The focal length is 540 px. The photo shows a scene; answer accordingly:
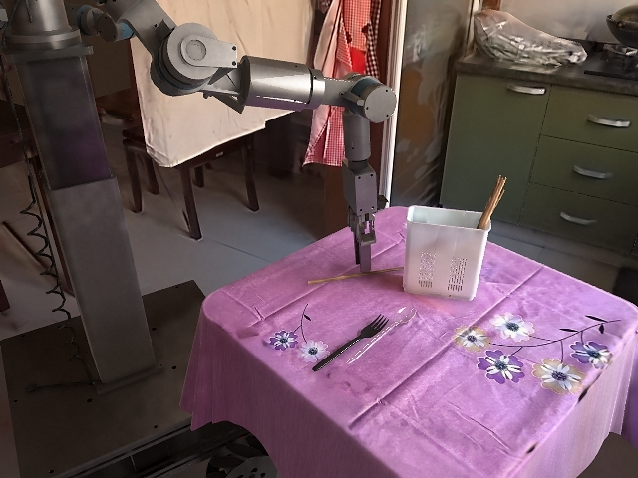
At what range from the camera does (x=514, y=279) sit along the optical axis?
1093 mm

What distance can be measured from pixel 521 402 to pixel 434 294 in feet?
0.925

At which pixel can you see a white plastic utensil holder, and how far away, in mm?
[457, 235], 964 mm

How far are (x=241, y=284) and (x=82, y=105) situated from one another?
1.561 ft

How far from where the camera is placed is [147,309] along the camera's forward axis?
1663mm

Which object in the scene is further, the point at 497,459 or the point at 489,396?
the point at 489,396

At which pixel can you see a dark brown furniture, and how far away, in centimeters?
(251, 189), 284.7 centimeters

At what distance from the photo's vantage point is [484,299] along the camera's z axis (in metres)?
1.037

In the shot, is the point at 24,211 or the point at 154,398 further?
the point at 154,398

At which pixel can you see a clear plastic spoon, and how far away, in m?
(411, 311), 0.999 m

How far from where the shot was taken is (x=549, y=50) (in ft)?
7.436

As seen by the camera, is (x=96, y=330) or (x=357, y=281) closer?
(x=357, y=281)

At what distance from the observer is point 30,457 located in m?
1.206

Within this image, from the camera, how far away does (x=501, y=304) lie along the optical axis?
1.023 meters

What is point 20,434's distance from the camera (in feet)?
4.133

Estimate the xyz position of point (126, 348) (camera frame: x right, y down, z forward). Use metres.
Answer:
(-0.490, 0.277, 1.364)

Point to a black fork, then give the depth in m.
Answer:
(326, 360), 0.887 m

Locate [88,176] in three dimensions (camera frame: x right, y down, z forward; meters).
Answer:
(-0.487, -0.131, 1.133)

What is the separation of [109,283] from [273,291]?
0.448 meters

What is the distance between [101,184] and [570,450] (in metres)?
1.023

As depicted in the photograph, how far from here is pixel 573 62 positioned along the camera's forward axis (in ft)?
7.468
